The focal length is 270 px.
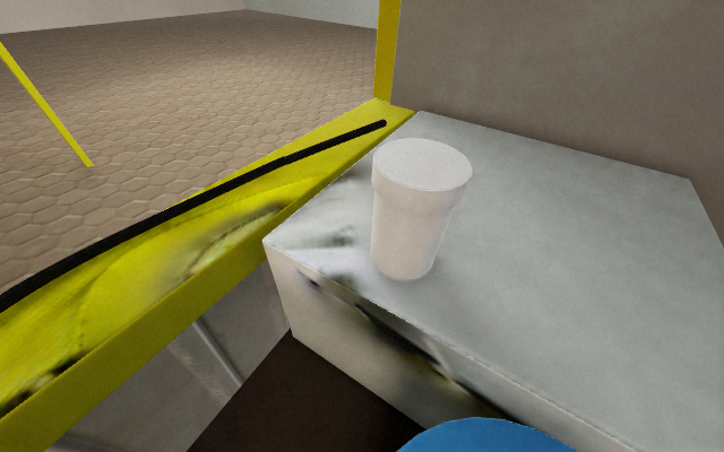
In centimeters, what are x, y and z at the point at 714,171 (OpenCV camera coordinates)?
(34.6, -5.4, 26.4)

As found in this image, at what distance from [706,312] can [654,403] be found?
0.084 m

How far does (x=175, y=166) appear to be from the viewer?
6.064 ft

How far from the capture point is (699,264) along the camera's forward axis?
0.186 metres

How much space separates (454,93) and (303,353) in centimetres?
36.1

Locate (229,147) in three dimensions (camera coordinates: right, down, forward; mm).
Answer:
(-1021, -604, 2064)

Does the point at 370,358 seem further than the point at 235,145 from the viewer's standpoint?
No

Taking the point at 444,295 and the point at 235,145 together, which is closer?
the point at 444,295

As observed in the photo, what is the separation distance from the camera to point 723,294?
169 mm

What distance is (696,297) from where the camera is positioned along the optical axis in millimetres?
167

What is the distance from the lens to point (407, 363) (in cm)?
17.9

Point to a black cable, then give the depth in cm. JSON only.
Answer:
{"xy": [263, 170], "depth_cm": 22.8}

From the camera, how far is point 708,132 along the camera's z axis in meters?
0.251

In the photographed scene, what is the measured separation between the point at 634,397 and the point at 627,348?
0.085ft

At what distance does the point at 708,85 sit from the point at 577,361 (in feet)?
0.950

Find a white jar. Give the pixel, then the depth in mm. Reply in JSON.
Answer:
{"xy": [406, 238], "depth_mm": 139}

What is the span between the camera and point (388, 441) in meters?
0.237

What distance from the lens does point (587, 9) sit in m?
0.246
